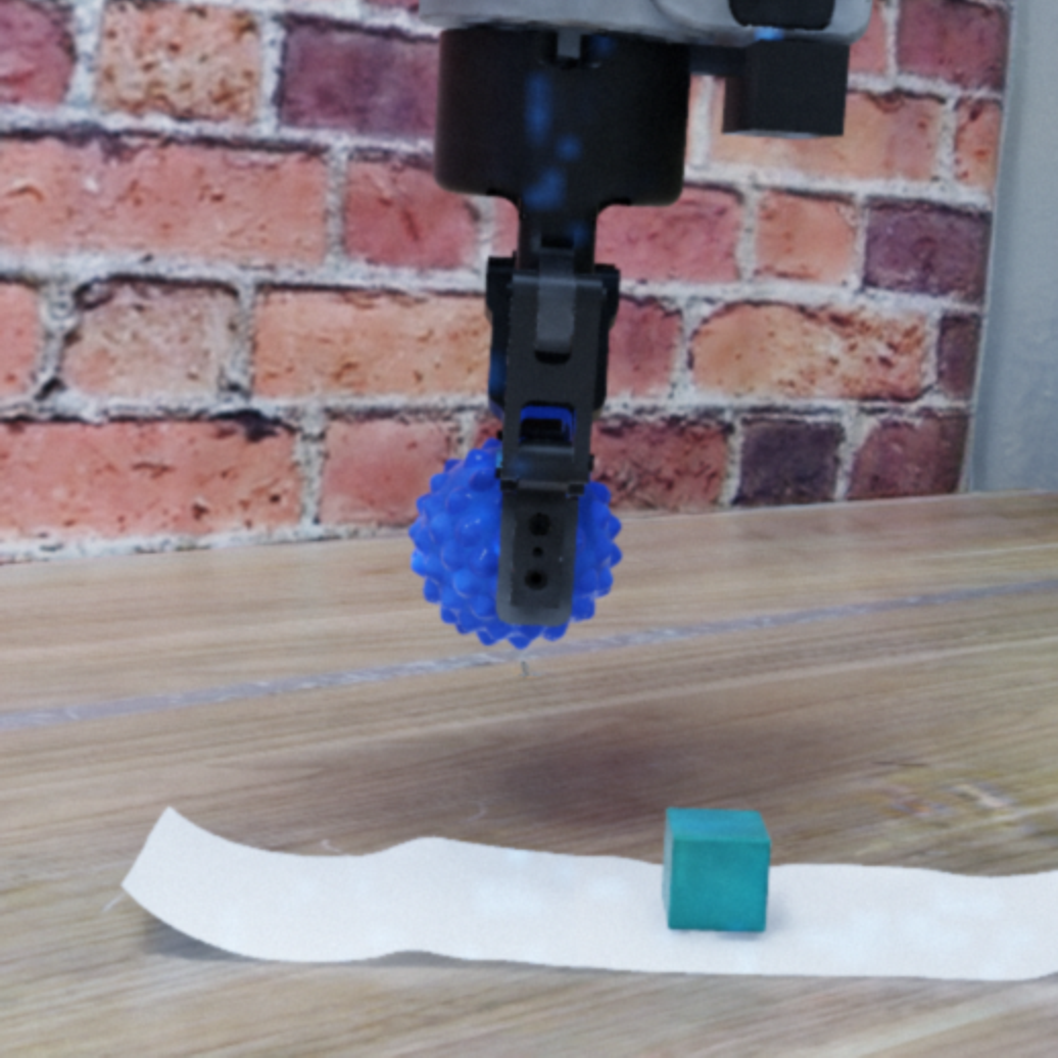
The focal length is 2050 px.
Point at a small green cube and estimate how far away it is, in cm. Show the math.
Pixel: (701, 891)
Edge pixels: (712, 931), (719, 808)
Size in the image = √((719 − 712)² + (931 − 808)²) = 123 px
Actual size ≈ 3.4 cm
Depth = focal length × actual size / size in the image = 2050 × 3.4 / 123 = 56.7 cm
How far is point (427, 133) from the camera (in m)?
1.126
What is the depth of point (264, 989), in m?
0.495
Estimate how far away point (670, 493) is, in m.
1.269
